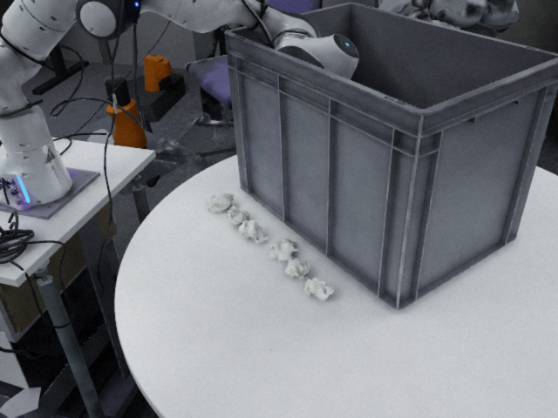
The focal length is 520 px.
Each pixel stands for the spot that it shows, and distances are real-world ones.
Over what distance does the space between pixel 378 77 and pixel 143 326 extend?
852 mm

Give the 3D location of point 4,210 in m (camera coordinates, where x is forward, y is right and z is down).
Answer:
(1.314, -0.692, 0.003)

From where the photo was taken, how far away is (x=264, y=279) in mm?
1121

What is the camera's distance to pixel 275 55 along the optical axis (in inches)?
41.13

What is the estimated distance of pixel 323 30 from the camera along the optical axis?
52.73 inches

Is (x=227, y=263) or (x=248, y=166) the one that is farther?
(x=248, y=166)

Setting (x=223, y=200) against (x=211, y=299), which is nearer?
(x=211, y=299)

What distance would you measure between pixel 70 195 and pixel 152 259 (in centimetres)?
33.4

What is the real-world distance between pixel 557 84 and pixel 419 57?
330 mm

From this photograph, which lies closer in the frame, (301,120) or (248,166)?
(301,120)

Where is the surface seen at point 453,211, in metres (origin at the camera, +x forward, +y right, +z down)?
(0.993, 0.333, 0.004)

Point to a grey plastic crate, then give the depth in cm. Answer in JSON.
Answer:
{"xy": [413, 203], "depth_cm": 89.8}

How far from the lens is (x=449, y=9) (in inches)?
71.48

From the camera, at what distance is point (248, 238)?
4.081 feet

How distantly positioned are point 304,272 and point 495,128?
47.3cm

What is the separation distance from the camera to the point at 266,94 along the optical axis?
3.772ft

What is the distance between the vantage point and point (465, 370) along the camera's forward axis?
2.984 ft

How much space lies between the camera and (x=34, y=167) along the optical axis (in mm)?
1274
